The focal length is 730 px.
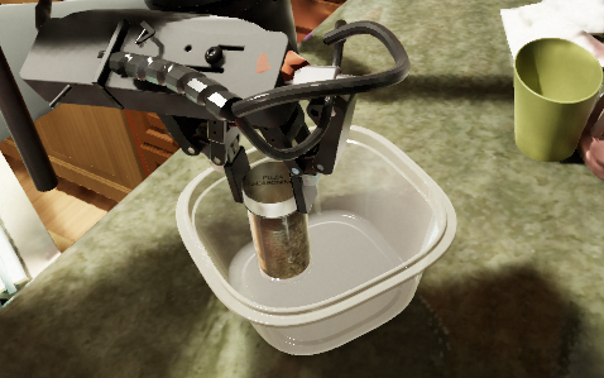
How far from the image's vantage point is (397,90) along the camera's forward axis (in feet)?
2.63

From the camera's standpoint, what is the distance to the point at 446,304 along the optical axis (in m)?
0.58

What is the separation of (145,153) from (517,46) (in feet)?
3.44

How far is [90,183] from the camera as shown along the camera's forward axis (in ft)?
6.38

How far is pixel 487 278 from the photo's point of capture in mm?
595

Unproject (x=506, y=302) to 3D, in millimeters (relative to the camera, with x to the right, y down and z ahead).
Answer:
(160, 89, 575)

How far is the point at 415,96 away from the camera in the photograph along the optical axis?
31.06 inches

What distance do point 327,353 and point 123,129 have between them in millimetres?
1229

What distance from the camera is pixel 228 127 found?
18.42 inches

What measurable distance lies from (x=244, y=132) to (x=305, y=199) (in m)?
0.21

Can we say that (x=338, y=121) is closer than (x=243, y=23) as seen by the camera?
No

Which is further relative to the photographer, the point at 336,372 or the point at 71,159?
the point at 71,159

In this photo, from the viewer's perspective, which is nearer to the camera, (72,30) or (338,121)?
(72,30)

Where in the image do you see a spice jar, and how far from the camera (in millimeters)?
[273,249], 517 millimeters

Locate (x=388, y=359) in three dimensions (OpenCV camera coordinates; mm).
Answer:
(64, 127, 547)

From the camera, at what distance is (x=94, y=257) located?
659 millimetres

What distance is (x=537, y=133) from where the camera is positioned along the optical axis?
2.196 feet

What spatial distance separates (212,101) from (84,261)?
0.43 m

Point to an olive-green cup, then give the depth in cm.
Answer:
(559, 67), 69.8 cm
